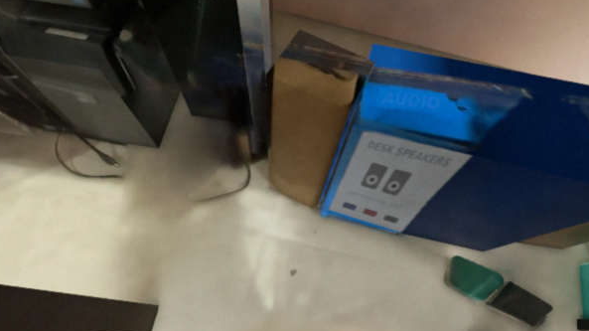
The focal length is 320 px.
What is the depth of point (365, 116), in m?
0.47
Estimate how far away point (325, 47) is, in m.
0.47
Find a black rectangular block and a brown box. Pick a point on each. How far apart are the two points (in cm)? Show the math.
Black rectangular block: pixel (519, 309), depth: about 64.1 cm
Brown box: pixel (325, 81), depth: about 44.5 cm
Gap in the image plane: about 56.9 cm
Depth gap = 64.1 - 44.5 = 19.6 cm
Straight-line distance = sqrt(gap in the image plane^2 + depth gap^2) = sqrt(56.9^2 + 19.6^2) = 60.2 cm
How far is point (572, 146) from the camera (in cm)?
43.2
